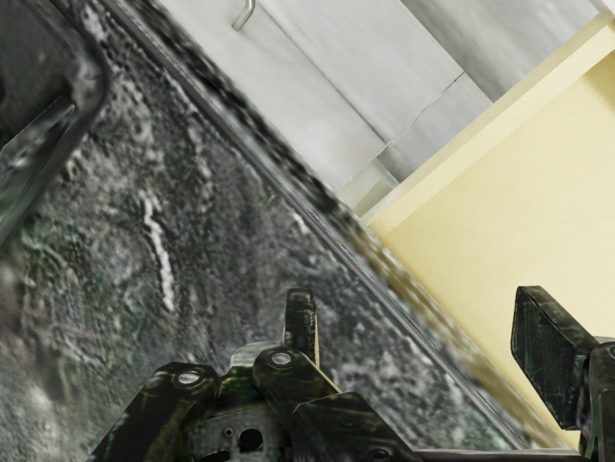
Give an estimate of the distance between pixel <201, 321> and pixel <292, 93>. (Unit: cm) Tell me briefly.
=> 19.0 centimetres
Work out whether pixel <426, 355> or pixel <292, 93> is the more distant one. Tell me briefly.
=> Pixel <292, 93>, by depth.
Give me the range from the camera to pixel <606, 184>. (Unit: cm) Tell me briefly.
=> Somewhere near 42.9 centimetres.
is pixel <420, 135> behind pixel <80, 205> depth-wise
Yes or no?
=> yes
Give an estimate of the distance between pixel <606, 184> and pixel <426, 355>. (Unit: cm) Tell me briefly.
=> 19.8 centimetres
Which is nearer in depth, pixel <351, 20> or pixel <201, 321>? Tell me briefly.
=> The closer one is pixel <201, 321>.
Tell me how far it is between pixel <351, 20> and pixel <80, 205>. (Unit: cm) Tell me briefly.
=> That's roughly 43.5 centimetres.
